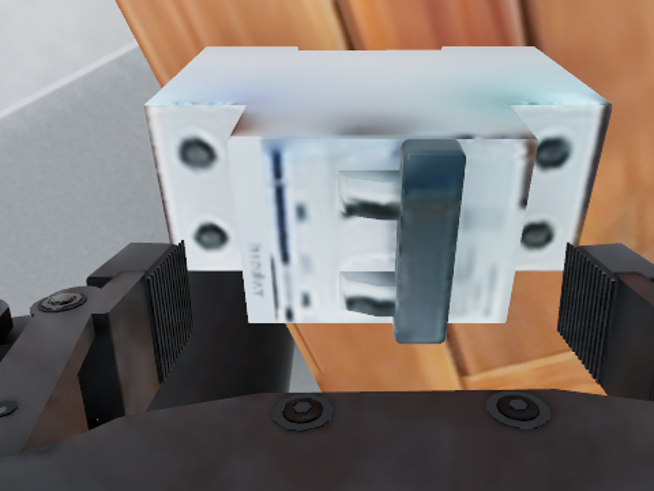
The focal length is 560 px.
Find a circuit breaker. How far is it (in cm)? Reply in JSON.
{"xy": [423, 191], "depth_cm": 9.0}
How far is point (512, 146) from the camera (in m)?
0.093
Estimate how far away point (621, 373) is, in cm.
7.8
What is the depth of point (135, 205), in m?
0.525
